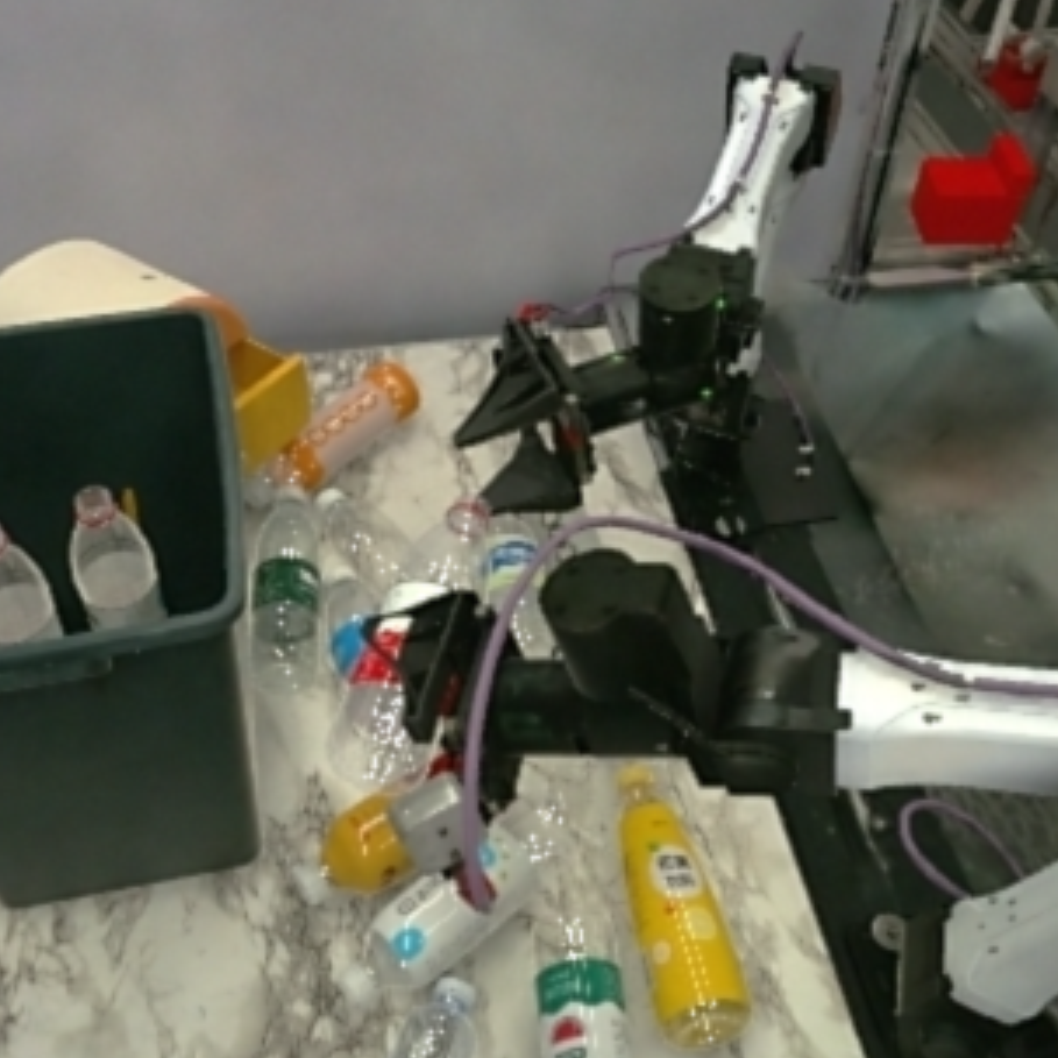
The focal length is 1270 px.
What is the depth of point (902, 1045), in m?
0.895
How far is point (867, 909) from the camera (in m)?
0.994
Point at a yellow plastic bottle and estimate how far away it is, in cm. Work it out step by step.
Pixel: (675, 913)
Opposite edges: (626, 778), (715, 1047)
Apparent size = √((715 − 626)² + (1047 − 778)²) = 283 px
Actual size ≈ 21.2 cm
Depth = focal length × actual size / apparent size = 1270 × 21.2 / 283 = 95.1 cm
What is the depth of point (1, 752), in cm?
82.1
